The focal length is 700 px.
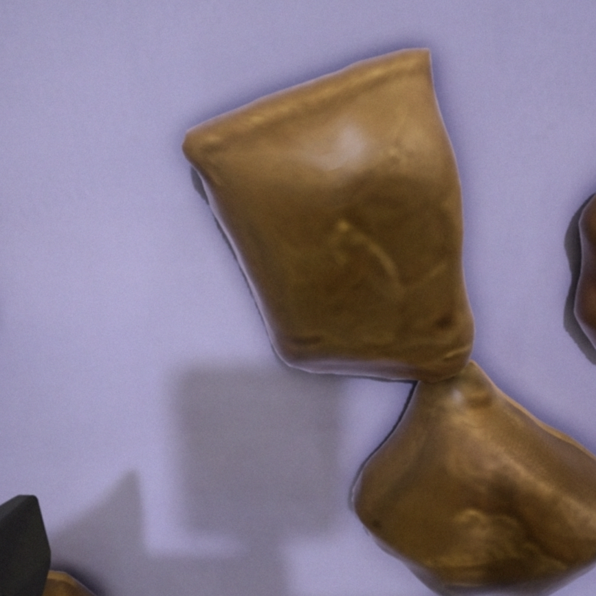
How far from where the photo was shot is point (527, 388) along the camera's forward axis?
0.613 feet

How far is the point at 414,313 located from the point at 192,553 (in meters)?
0.12

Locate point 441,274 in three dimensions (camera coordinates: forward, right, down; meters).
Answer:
(0.147, 0.030, -0.005)

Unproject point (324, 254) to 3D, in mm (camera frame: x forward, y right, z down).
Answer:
(141, 5, -9)

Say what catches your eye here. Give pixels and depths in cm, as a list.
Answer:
- brown dough portion (456,490): 17.1 cm

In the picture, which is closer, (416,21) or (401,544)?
(416,21)

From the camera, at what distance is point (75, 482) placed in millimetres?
207

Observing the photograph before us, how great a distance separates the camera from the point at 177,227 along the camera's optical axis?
0.561ft

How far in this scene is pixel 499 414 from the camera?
0.565 ft

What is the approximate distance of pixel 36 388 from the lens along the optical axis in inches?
7.59

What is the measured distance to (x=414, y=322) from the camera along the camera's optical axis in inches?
5.94

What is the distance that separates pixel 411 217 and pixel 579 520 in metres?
0.10

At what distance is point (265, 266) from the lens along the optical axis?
14.6cm

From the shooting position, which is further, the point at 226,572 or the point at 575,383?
the point at 226,572

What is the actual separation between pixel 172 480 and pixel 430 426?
8.0 centimetres

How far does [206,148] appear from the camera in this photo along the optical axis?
14.0cm

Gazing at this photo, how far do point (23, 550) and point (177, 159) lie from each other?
0.303ft
